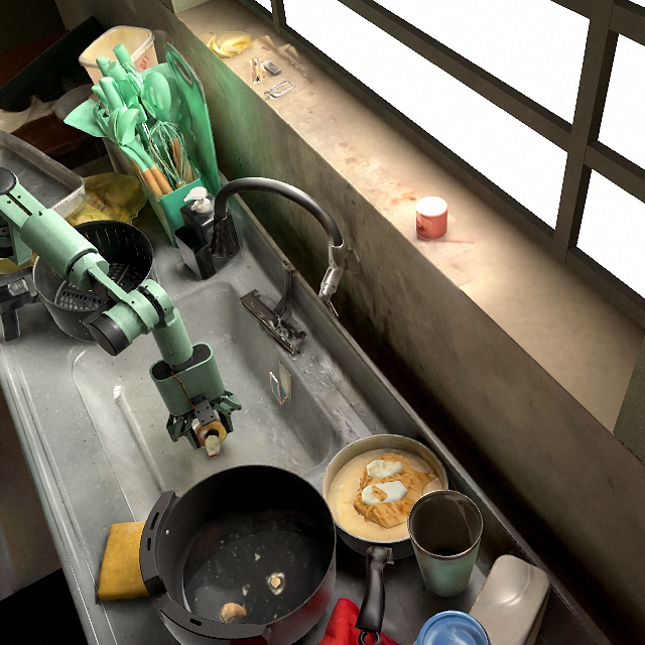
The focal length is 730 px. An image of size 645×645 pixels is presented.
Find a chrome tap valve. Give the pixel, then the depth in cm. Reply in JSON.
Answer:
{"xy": [334, 274], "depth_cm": 115.5}

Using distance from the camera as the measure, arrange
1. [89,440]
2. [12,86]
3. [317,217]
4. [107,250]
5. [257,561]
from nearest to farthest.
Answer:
[257,561]
[317,217]
[89,440]
[107,250]
[12,86]

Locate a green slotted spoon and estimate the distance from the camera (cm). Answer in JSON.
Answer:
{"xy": [152, 100], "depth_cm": 134.6}

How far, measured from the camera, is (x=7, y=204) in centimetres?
104.9

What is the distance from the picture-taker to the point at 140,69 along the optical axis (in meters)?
1.45

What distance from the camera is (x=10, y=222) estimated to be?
1.04 metres

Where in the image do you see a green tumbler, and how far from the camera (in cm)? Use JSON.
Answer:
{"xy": [453, 542], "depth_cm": 97.9}

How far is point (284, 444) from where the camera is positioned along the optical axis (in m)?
1.28

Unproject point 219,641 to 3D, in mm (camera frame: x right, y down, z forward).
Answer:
(-118, 364, 837)

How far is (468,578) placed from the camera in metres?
0.94

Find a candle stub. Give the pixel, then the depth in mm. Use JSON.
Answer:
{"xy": [430, 212], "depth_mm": 934}

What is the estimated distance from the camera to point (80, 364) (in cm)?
132.9

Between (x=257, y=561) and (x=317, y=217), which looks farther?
(x=317, y=217)

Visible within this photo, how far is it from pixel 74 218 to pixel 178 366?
0.53 meters

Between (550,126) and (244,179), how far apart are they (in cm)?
48.2

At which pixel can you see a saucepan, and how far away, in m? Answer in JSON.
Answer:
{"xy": [362, 535], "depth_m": 0.993}

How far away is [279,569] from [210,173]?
78.9cm

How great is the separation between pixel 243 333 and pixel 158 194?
0.31 metres

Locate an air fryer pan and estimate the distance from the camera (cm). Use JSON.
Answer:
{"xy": [199, 537], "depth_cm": 104.7}

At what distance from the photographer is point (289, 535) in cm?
103.2

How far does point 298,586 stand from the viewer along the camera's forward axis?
3.224ft

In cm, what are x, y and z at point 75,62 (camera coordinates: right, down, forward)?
(-71.9, -75.4, 213.0)

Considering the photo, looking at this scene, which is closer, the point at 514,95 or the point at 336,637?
the point at 514,95
